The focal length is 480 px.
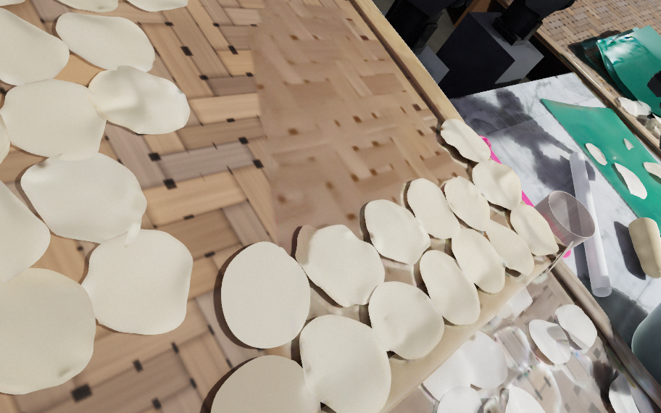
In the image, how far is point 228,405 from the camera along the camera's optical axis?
0.23m

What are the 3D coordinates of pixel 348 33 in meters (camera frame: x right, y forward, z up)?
(0.018, 0.504, 0.181)

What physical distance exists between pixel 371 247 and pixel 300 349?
0.10m

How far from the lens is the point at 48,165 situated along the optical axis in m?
0.25

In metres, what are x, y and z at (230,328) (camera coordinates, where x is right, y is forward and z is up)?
(-0.053, 0.252, -0.065)

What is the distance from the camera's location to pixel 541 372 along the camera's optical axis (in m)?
0.40

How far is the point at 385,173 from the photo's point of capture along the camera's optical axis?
40.4 centimetres

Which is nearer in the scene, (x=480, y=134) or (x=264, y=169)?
(x=264, y=169)

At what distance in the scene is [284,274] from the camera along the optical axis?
0.29 meters

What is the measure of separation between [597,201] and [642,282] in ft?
0.45

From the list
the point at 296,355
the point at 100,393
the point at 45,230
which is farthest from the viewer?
the point at 296,355

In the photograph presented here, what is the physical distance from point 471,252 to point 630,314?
32.2 centimetres

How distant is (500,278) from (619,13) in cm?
116.9

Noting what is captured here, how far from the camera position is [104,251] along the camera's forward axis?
9.39 inches

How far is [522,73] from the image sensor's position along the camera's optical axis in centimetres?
103.2

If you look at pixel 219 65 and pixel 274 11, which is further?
pixel 274 11

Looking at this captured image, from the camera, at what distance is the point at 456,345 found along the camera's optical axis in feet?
1.10

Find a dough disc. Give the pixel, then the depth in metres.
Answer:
(340, 380), 0.269 metres
